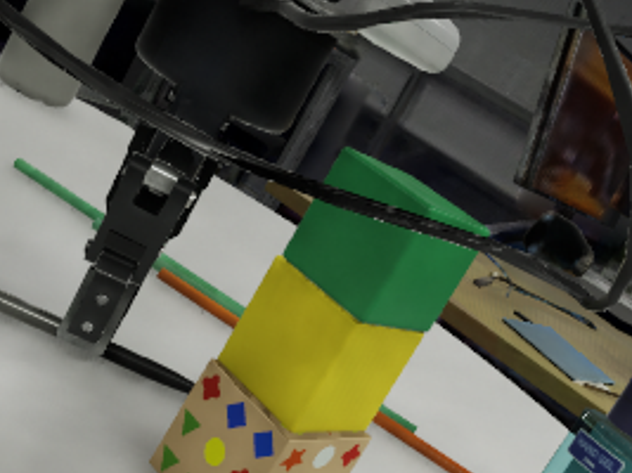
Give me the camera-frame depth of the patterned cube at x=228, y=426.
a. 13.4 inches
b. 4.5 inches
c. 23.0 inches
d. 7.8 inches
a.
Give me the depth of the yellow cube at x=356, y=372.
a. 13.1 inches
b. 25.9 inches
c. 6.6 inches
a.
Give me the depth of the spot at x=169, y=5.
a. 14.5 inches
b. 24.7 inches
a.
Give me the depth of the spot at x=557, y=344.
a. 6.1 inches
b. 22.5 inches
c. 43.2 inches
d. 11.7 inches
c.
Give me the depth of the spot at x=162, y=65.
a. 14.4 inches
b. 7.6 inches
a.
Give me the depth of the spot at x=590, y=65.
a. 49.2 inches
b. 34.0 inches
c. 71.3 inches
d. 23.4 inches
c.
